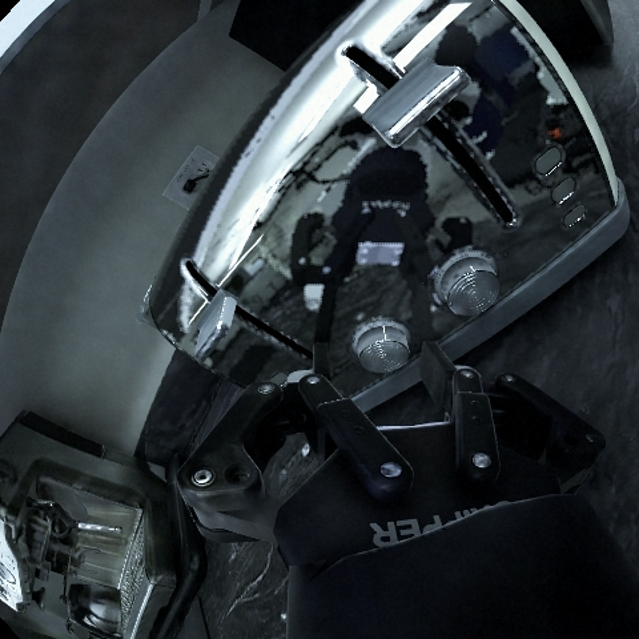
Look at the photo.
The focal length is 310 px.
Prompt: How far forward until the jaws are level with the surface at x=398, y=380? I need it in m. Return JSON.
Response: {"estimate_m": 0.008}

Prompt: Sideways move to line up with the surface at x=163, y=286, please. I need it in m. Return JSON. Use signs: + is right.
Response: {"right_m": -0.123}

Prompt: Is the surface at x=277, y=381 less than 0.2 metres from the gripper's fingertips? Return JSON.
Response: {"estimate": true}

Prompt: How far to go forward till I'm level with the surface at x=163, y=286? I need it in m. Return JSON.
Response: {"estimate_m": 0.009}

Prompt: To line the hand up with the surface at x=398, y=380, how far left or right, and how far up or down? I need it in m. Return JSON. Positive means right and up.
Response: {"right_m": 0.018, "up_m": -0.021}

